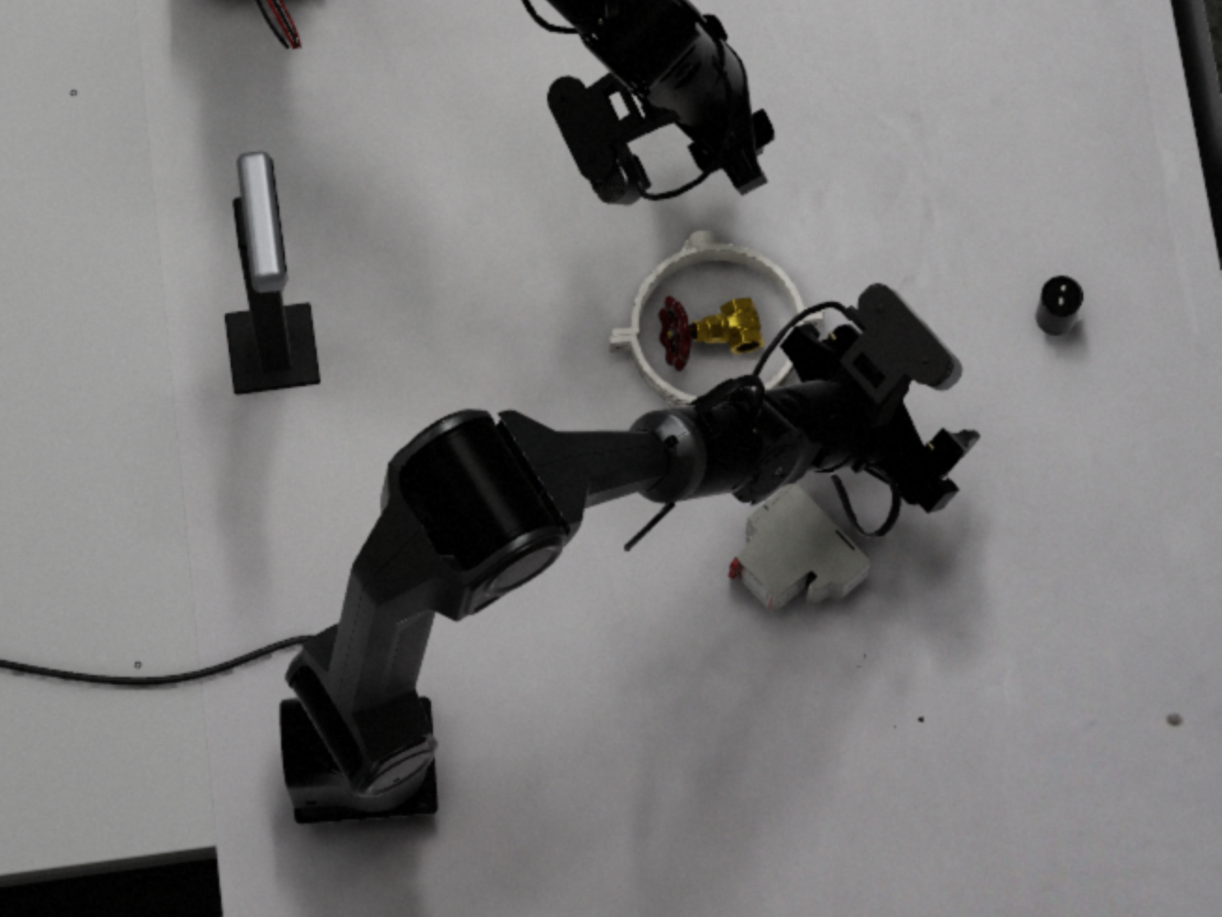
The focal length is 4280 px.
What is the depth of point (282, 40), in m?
3.02
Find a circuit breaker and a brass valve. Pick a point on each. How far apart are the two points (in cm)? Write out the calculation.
Circuit breaker: pixel (804, 552), depth ≈ 286.0 cm
Brass valve: pixel (739, 319), depth ≈ 292.8 cm
Gap in the image plane ≈ 16.1 cm
Depth gap = 292.8 − 286.0 = 6.8 cm
Straight-line distance = √(gap in the image plane² + depth gap²) = √(16.1² + 6.8²) = 17.5 cm
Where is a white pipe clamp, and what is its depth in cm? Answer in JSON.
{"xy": [700, 246], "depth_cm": 295.0}
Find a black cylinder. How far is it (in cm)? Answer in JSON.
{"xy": [1050, 310], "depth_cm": 290.8}
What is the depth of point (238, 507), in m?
2.91
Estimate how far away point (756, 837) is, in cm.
283.0
